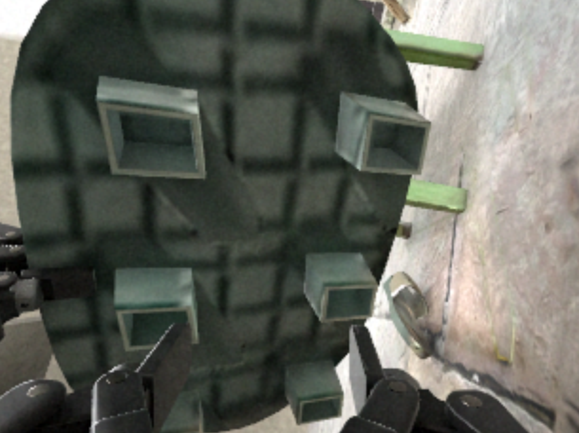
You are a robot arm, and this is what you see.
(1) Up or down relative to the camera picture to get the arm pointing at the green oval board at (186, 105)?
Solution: up
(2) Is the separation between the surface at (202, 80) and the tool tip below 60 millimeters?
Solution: no
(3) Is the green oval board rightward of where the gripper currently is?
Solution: no
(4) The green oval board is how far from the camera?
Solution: 185 millimeters
